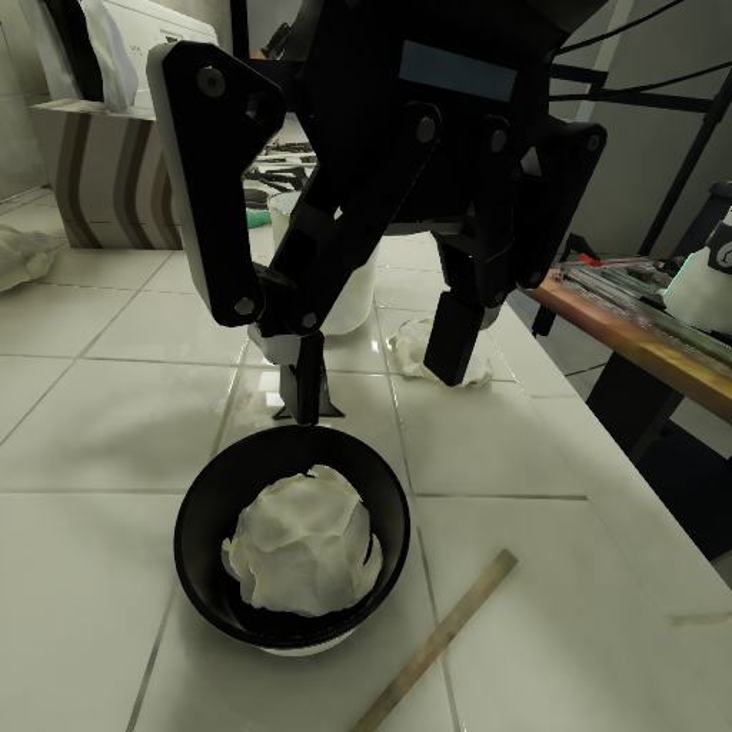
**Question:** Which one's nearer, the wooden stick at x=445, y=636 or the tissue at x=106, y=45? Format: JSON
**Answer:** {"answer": "wooden stick"}

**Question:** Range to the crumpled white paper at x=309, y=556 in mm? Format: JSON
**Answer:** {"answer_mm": 148}

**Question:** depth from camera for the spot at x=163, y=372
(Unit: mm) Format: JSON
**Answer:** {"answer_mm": 279}

